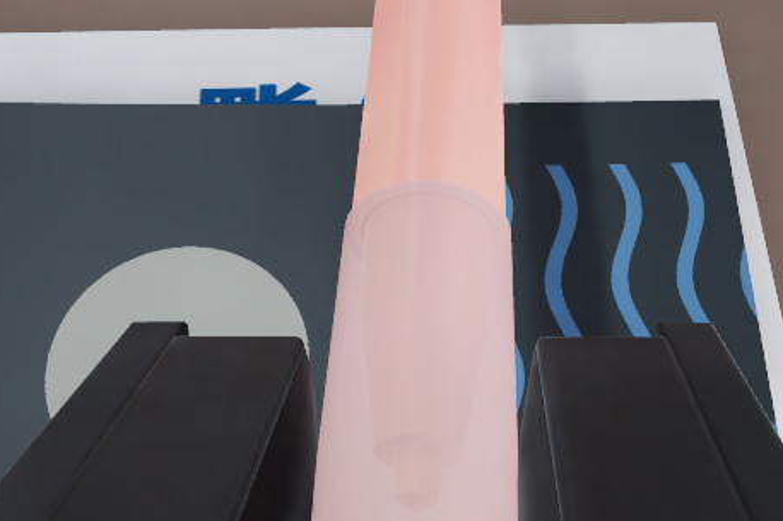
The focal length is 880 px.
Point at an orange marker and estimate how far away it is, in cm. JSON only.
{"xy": [421, 123], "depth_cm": 7.9}
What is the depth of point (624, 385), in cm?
6.5
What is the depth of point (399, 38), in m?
0.087
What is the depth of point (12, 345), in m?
0.163
